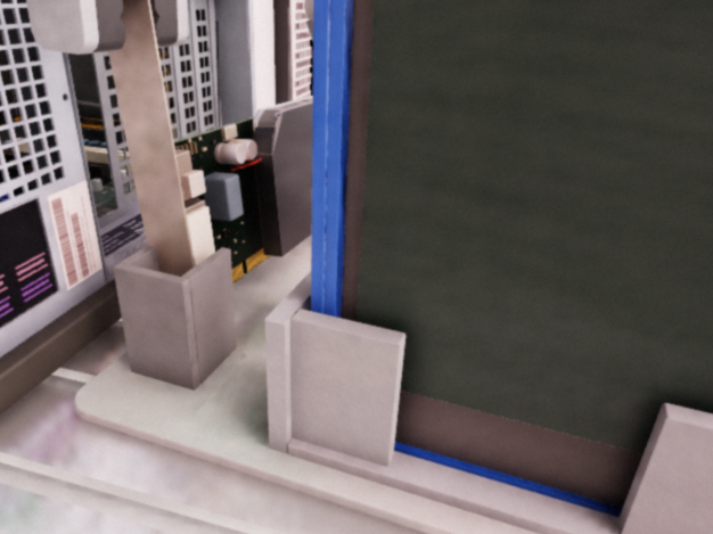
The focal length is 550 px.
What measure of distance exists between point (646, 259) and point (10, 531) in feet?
0.554

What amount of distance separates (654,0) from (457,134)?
0.042 meters

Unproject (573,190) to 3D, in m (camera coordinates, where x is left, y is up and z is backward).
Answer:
(-0.045, 0.016, -0.116)

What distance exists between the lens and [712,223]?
10.9 centimetres

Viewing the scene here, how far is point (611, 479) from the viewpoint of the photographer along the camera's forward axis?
0.145 m

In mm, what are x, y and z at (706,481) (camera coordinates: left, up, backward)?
(-80, -49, -126)

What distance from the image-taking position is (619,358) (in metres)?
0.128

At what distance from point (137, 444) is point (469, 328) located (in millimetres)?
110

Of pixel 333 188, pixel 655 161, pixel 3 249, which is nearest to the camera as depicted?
pixel 655 161

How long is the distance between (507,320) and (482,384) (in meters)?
0.021

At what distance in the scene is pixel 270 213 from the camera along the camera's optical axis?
0.239 metres

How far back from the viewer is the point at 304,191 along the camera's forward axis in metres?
0.258

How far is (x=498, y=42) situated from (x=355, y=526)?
0.125m

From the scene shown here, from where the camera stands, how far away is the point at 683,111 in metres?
0.103

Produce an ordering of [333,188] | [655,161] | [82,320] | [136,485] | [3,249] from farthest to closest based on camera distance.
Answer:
[82,320] → [3,249] → [136,485] → [333,188] → [655,161]

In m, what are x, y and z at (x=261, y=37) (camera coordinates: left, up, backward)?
(0.058, 0.140, -0.337)

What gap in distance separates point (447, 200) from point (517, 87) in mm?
28

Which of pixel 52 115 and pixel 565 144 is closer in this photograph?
pixel 565 144

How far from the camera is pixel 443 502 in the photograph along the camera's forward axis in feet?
0.500

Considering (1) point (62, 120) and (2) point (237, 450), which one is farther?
(1) point (62, 120)

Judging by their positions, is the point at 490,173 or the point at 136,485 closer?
the point at 490,173

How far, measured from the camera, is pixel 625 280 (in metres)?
0.120

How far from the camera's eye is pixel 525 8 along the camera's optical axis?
105 millimetres
